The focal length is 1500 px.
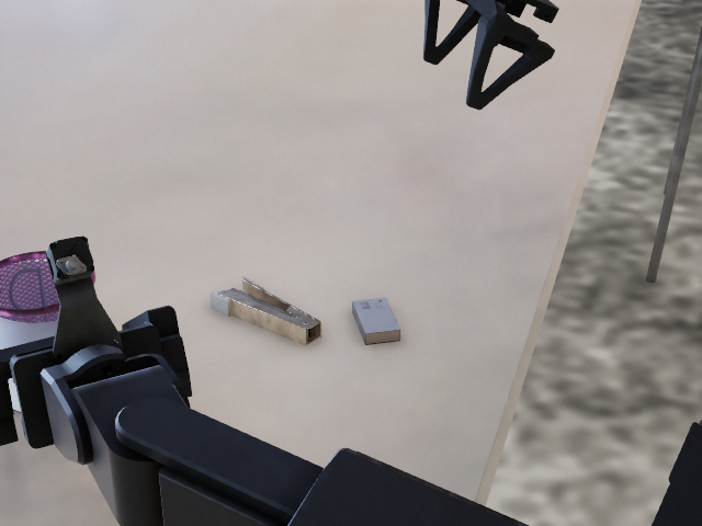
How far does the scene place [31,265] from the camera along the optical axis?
1153mm

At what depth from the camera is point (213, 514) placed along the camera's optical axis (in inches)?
33.11

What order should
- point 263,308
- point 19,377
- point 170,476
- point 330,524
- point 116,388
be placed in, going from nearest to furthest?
point 330,524
point 170,476
point 116,388
point 19,377
point 263,308

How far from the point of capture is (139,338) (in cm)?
102.9

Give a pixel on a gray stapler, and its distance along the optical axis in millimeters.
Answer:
(295,326), 1200 millimeters

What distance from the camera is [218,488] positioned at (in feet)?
2.75

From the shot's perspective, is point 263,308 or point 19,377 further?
point 263,308

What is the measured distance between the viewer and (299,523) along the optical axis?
0.78 m

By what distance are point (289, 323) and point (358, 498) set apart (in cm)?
43.1

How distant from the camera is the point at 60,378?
959mm

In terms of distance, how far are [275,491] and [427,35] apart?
59.1 cm

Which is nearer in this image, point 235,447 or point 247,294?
point 235,447

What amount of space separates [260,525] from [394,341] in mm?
407

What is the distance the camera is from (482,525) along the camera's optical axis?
0.75 metres

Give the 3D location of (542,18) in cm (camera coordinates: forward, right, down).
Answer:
(121.7, 15.6, -20.0)

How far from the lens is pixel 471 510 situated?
0.76m

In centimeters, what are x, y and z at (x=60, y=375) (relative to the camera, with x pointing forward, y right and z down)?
(96.5, -18.7, 7.3)

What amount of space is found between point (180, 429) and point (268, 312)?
0.35 m
